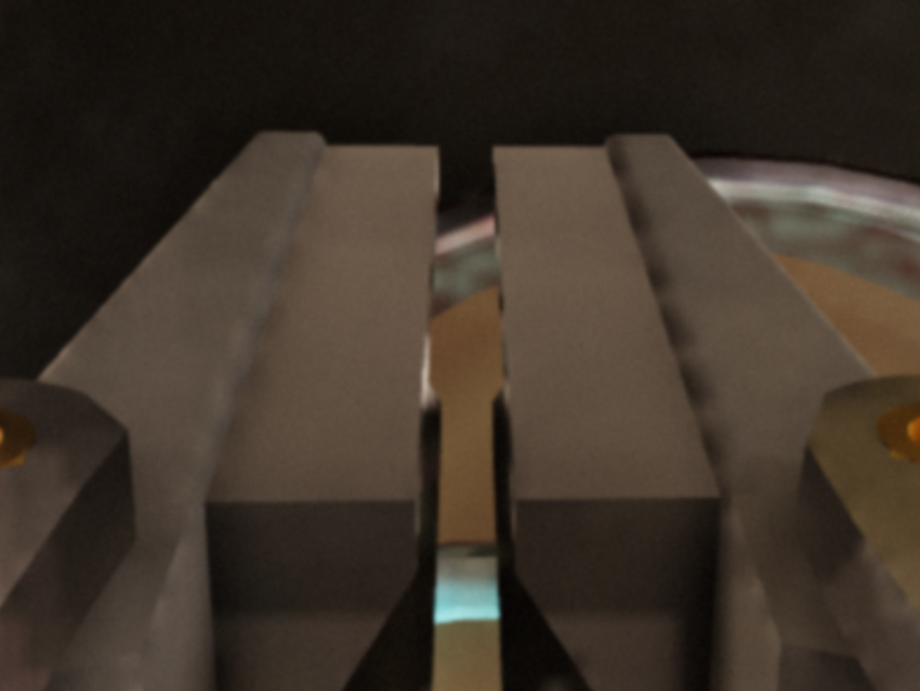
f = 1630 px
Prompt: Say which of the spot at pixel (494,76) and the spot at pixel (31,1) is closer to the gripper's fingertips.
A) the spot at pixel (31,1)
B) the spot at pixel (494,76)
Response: B)

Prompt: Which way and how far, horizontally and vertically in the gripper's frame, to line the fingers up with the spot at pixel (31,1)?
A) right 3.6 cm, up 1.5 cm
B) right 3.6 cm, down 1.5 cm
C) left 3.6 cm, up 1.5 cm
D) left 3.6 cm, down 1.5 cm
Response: C)

